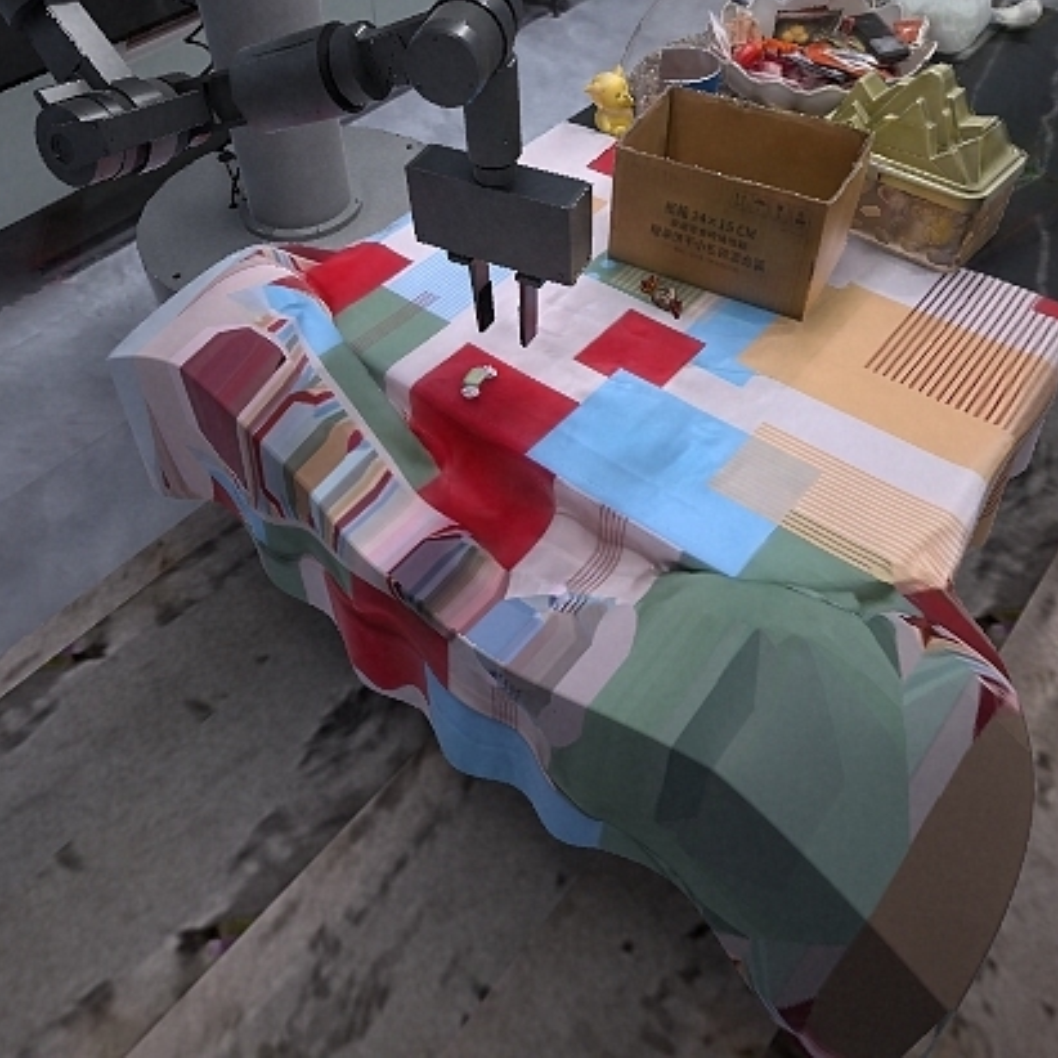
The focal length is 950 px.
Question: The brown cardboard box @ (745,207) — how wide is it in reality?
[1] 14 cm [2] 27 cm
Answer: [2] 27 cm

Question: In this picture, how far from the camera is the olive green mountain-shaped lid @ (938,117)?
[1] 45 cm [2] 102 cm [3] 67 cm
Answer: [2] 102 cm

